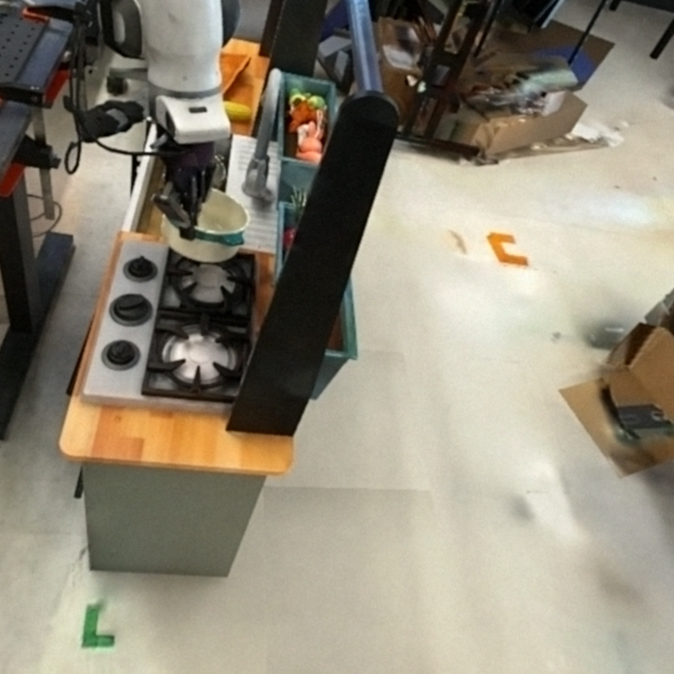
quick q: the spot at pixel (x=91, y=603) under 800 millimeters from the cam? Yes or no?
No

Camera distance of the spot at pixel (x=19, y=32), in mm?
1003 millimeters

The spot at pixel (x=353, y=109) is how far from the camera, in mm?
470 millimeters

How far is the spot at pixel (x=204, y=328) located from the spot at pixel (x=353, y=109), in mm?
493 millimeters

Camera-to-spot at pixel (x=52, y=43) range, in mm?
1030 millimeters

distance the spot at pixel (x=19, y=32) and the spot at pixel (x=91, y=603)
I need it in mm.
1019 millimeters

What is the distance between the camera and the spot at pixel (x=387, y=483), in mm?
1511 millimeters

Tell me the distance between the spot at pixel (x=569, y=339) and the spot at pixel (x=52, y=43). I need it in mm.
1618 millimeters

